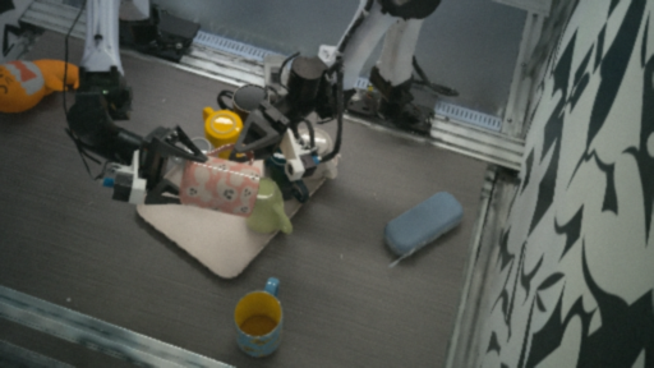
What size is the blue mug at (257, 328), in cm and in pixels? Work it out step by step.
Actual size ~ 12.3 cm
Edges: (257, 291), (257, 356)
Apparent size = 356 - 291 = 65 px
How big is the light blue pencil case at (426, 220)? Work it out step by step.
Actual size ~ 17.7 cm
Edges: (388, 245), (458, 201)
Apparent size = sqrt((458 - 388)**2 + (245 - 201)**2) = 83 px
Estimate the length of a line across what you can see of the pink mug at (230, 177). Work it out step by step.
Actual size ~ 12.2 cm
Edges: (184, 168), (259, 184)
Apparent size = sqrt((259 - 184)**2 + (184 - 168)**2) = 77 px
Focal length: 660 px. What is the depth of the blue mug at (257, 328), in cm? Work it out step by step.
Depth = focal length * actual size / apparent size = 660 * 12.3 / 65 = 124.9 cm
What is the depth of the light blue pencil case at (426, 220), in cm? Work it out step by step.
Depth = focal length * actual size / apparent size = 660 * 17.7 / 83 = 140.7 cm
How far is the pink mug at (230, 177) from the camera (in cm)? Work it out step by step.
Depth = focal length * actual size / apparent size = 660 * 12.2 / 77 = 104.6 cm
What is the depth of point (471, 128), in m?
1.53
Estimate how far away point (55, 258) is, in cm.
128.8
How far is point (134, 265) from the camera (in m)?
1.29
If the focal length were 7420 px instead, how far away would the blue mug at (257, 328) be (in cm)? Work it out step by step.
Depth = focal length * actual size / apparent size = 7420 * 12.3 / 65 = 1404.1 cm
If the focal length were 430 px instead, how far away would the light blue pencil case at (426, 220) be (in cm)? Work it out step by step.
Depth = focal length * actual size / apparent size = 430 * 17.7 / 83 = 91.7 cm
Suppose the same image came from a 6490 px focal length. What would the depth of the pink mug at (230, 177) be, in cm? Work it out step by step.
Depth = focal length * actual size / apparent size = 6490 * 12.2 / 77 = 1028.3 cm
